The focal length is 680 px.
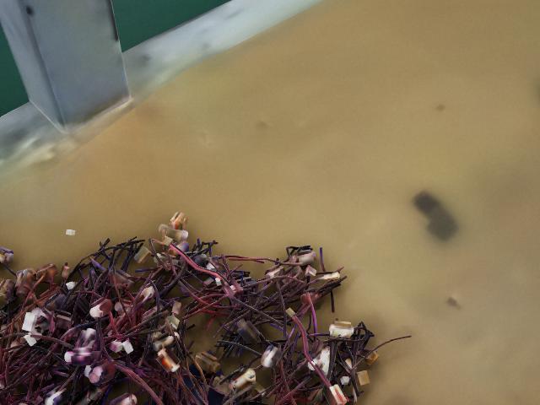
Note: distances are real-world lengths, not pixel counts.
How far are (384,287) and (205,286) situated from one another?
0.085 metres

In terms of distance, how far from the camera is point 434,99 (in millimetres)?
403

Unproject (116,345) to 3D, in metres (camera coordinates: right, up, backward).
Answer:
(-0.061, -0.057, -0.269)

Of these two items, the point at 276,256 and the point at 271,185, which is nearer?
the point at 276,256

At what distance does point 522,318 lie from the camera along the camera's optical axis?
12.43 inches

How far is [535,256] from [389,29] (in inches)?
7.16

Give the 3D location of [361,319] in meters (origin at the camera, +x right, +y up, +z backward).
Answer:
(0.042, -0.054, -0.313)

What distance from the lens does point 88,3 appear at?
1.082ft

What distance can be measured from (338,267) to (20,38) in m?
0.192

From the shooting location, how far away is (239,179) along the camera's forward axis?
0.361 m

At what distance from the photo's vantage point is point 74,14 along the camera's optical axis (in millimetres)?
328

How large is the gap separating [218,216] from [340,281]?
0.242 feet

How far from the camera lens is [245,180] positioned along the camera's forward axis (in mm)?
360

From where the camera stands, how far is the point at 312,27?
17.33 inches

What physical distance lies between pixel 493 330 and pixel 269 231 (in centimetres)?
11.5

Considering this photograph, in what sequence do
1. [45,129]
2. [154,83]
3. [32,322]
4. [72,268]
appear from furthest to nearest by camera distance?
[154,83], [45,129], [72,268], [32,322]

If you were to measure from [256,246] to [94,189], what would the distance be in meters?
0.091

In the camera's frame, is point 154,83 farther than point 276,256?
Yes

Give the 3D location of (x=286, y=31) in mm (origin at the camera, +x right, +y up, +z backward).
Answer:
(11, 110, -437)

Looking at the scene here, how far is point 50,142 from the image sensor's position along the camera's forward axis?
37.4 centimetres

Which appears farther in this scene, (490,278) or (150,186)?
(150,186)

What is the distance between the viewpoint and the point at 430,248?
1.108 feet

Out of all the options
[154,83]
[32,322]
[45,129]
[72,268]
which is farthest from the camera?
[154,83]
